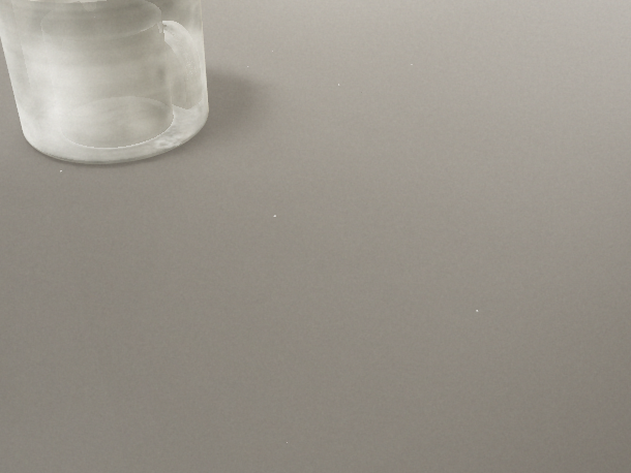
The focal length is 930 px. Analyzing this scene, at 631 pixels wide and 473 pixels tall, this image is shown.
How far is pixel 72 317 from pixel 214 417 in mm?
48

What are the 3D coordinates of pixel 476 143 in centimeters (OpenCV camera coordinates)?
(4.8, -2.8, 28.1)

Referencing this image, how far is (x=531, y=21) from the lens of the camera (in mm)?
360

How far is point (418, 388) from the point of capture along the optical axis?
19.4 centimetres

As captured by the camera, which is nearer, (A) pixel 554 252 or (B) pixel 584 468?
(B) pixel 584 468

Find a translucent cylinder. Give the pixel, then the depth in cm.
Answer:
(97,70), 25.5 cm

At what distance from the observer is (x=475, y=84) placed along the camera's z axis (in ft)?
1.03

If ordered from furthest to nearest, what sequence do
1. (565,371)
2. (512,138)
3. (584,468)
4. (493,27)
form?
(493,27) > (512,138) > (565,371) > (584,468)

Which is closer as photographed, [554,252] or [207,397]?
[207,397]

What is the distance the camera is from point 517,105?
301 mm

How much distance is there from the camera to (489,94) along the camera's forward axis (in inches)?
12.12

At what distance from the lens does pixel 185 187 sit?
0.26 metres

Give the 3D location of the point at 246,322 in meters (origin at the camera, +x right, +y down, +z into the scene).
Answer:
(-0.016, 0.020, 0.213)

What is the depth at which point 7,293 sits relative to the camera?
22.3 cm

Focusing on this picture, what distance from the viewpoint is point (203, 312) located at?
0.708ft

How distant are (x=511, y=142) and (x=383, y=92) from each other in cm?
5.1

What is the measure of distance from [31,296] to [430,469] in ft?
0.34
